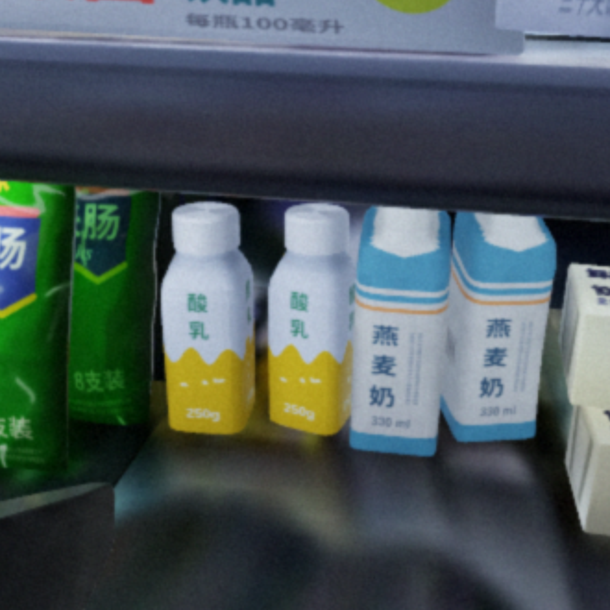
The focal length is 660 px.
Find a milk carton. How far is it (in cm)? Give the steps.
Location: (390, 280)
Endpoints: (353, 329), (445, 334)
Size in the image = √((445 - 353)² + (334 - 329)²) = 92 px
Actual size ≈ 5.0 cm
Distance from the camera = focal length × actual size / size in the image = 660 × 5.0 / 92 = 35.9 cm
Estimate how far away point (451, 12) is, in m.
0.182
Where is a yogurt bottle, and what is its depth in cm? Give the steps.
Location: (215, 313)
Endpoints: (164, 346), (254, 343)
Size in the image = √((254 - 164)² + (346 - 343)²) = 90 px
Actual size ≈ 5.3 cm
Distance from the camera = focal length × actual size / size in the image = 660 × 5.3 / 90 = 38.9 cm
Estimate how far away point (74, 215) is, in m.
0.359
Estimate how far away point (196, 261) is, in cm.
35.8
